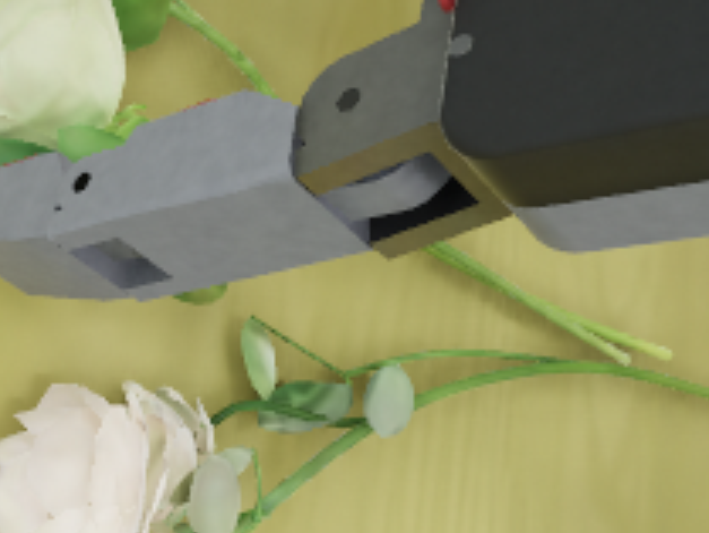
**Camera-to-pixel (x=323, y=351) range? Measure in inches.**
The depth is 17.8 inches.

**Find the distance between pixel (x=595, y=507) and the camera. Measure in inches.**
The camera is 19.8 inches from pixel (x=595, y=507).

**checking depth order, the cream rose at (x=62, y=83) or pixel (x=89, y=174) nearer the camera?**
Looks like pixel (x=89, y=174).

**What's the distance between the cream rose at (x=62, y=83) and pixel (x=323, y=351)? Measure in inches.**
I'd say 5.6 inches.

